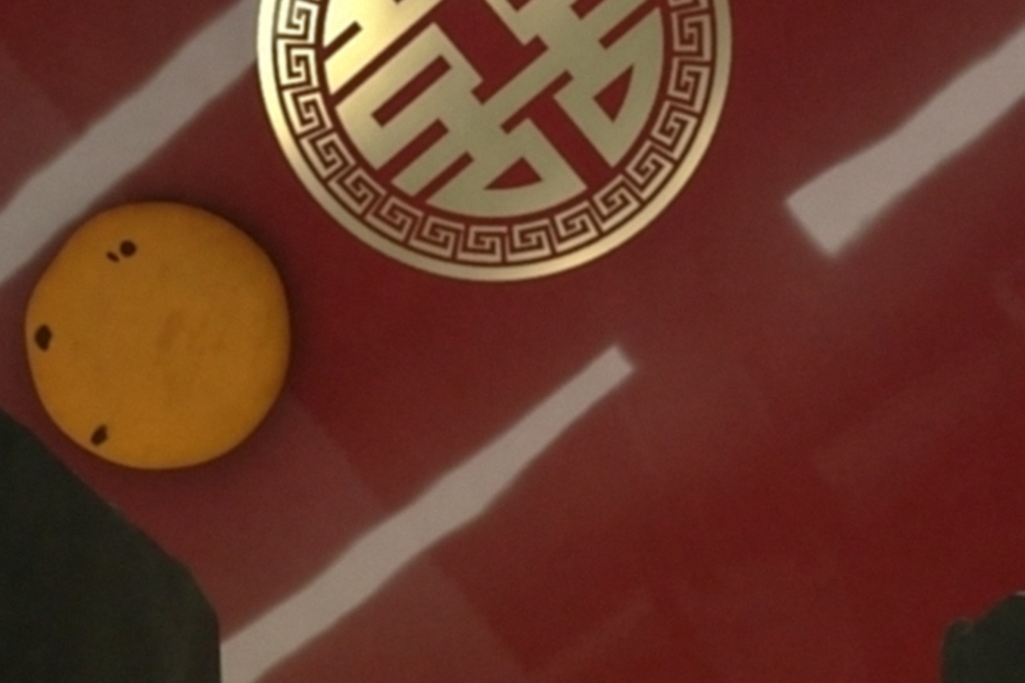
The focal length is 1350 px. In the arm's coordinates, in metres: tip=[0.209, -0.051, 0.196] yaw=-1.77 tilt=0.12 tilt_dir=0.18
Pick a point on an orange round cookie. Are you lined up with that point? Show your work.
Orange round cookie: pixel (143, 299)
Spot straight below the gripper: (545, 273)
Gap right in the image ≈ -0.061 m
Gap up in the image ≈ -0.003 m
Image right, in the arm's axes = (cos(yaw), sin(yaw)) = (cos(-1.77), sin(-1.77)) = (-0.198, -0.980)
Image up, in the arm's axes = (-sin(yaw), cos(yaw)) = (0.980, -0.198)
Move = gap right * image right + gap up * image up = -0.061 * (-0.198, -0.980) + (-0.003) * (0.980, -0.198) = (0.009, 0.060) m
Goal = tip + move = (0.209, -0.051) + (0.009, 0.060) = (0.218, 0.009) m
Length of the move = sqrt(0.009^2 + 0.060^2) = 0.061 m
Lined up (within 0.02 m)? 0.061 >= 0.02, so no
